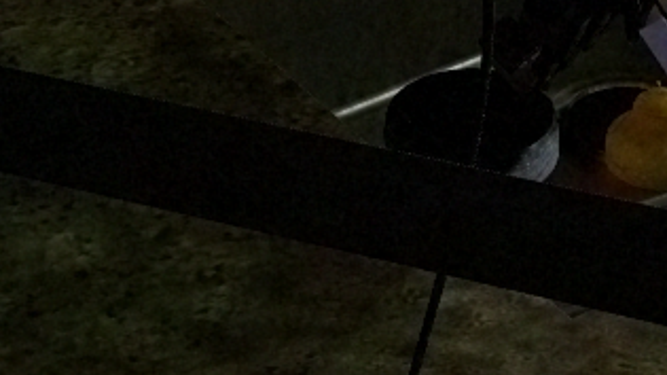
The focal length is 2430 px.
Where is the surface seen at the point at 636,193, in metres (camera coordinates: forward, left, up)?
(1.468, -0.183, -0.004)

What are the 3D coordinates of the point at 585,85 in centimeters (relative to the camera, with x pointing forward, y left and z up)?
(156.2, -16.2, 6.5)

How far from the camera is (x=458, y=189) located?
0.574m

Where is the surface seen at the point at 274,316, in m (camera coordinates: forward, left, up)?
(1.140, 0.028, -0.060)

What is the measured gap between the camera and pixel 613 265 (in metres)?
0.556

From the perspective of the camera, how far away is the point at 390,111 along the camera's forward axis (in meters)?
1.390

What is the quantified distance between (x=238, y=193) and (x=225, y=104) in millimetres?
696

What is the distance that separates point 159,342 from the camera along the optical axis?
1128 millimetres

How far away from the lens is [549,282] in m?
0.566

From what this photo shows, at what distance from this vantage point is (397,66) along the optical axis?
154.8 cm

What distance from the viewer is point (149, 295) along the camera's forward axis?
1155mm

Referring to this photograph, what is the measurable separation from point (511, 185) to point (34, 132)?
12.0 cm

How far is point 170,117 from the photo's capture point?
1.972ft

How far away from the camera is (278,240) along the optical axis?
3.893ft

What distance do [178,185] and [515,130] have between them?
2.716 feet
